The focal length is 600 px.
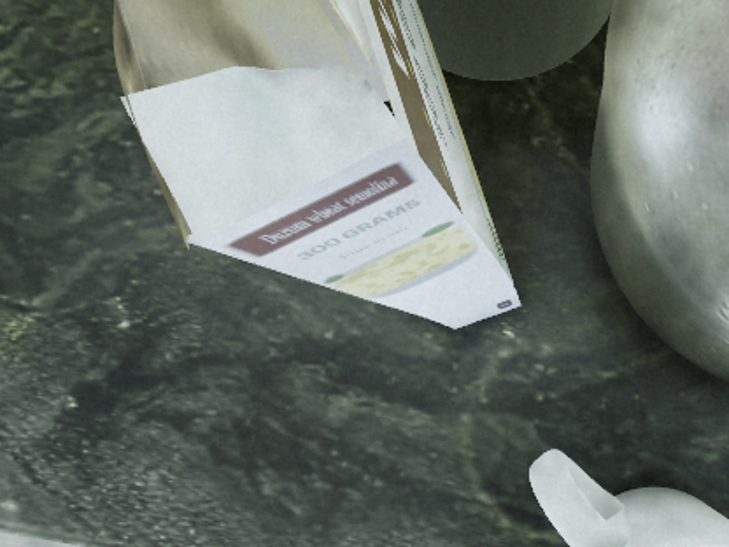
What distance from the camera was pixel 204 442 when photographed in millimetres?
257

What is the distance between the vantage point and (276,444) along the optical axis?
0.812ft

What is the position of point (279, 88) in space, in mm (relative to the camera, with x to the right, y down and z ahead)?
(-7, -19, 73)

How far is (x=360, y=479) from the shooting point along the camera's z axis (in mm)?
235

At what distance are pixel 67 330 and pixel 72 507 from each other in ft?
0.219

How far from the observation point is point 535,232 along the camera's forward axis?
22.9 cm

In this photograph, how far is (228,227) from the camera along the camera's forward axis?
0.267 feet

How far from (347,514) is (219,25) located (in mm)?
177

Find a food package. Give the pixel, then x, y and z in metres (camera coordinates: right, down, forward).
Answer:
(291, 39), at (-0.013, -0.052, 0.154)

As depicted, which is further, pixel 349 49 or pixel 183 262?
pixel 183 262

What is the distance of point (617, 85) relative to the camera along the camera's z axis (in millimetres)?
130

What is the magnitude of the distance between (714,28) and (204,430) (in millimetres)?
223

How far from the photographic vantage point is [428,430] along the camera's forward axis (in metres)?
0.230

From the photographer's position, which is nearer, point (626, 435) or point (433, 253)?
point (433, 253)

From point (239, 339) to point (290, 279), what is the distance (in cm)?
3.0

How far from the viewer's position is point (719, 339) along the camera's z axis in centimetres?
13.8

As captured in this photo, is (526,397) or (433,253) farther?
(526,397)

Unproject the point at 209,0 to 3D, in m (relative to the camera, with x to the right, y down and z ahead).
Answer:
(-0.022, -0.044, 0.116)
